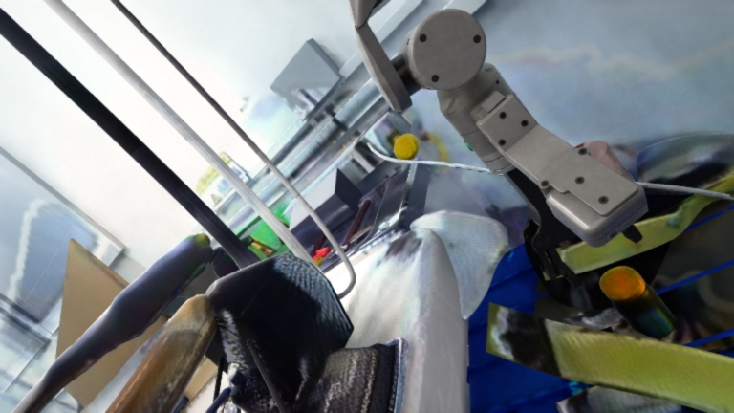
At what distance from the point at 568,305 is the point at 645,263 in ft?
0.351

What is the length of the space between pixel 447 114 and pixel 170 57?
23.4cm

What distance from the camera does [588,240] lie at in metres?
0.234

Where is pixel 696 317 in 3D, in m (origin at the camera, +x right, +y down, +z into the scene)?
(0.335, 0.113, 0.387)

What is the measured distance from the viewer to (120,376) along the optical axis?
64.8 centimetres

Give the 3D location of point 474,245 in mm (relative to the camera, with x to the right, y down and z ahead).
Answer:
(109, 39, 386)

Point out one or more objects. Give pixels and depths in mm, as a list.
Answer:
- clothes iron (263, 356): 246 mm
- small bottle (645, 310): 386 mm
- white cable (410, 162): 579 mm

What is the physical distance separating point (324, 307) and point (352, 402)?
6.8 cm

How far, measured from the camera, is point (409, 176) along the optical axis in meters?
0.540

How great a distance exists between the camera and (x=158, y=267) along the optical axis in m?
0.617

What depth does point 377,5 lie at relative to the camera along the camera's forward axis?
0.286m

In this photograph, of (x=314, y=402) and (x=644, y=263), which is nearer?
(x=314, y=402)

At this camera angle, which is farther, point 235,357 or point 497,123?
point 497,123

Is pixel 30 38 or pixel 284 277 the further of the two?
pixel 30 38

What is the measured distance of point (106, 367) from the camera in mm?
1074

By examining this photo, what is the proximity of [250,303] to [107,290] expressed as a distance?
80.8cm

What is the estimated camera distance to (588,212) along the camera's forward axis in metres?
0.229

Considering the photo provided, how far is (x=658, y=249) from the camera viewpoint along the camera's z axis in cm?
47.3
